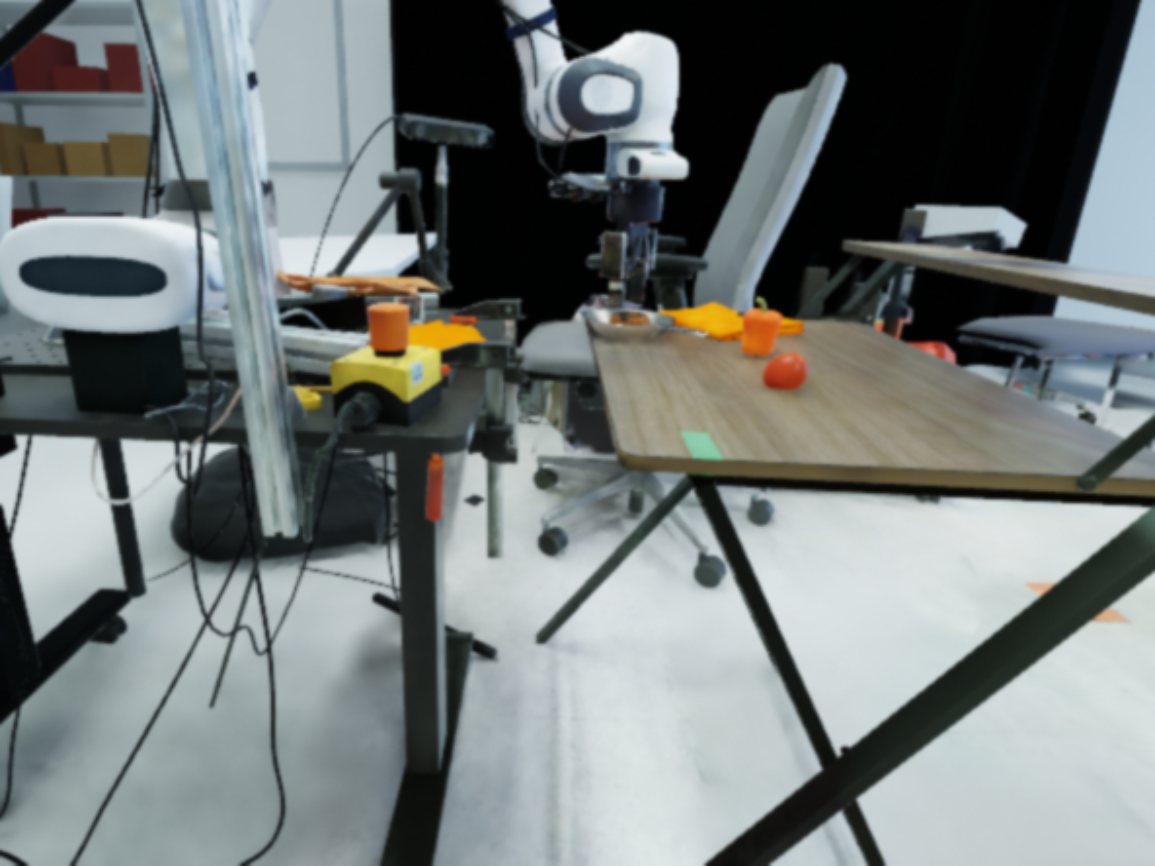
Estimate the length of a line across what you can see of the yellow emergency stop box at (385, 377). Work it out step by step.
True span ≈ 10.7 cm
Edge pixels: (385, 302), (385, 423)
Span in pixels = 423 − 302 = 121 px
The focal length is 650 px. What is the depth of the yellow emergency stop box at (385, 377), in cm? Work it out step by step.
Depth = focal length × true span / span in pixels = 650 × 10.7 / 121 = 57.5 cm
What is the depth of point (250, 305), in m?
0.50
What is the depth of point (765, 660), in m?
1.30
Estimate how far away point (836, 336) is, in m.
0.97
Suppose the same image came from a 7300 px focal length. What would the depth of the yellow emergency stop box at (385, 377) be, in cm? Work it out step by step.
Depth = focal length × true span / span in pixels = 7300 × 10.7 / 121 = 645.5 cm
